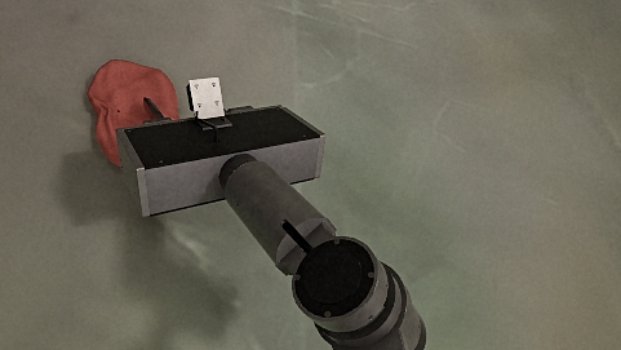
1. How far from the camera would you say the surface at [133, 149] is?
30.9 cm
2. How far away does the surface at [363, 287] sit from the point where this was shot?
22.3 cm
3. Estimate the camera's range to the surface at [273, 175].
29.7 cm
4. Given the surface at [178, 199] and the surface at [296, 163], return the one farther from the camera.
the surface at [296, 163]
